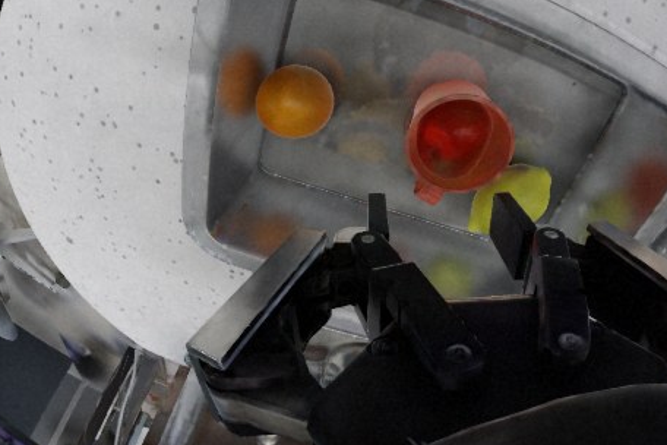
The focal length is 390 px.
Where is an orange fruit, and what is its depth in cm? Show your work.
Location: (293, 90)
Edges: (256, 101), (333, 101)
Apparent span = 333 - 256 = 77 px
Actual span ≈ 4.1 cm
Depth = focal length * actual span / apparent span = 390 * 4.1 / 77 = 20.8 cm
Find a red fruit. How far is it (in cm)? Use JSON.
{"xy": [461, 136], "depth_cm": 17.9}
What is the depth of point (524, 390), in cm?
6.5
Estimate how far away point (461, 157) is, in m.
0.184
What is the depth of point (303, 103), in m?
0.197
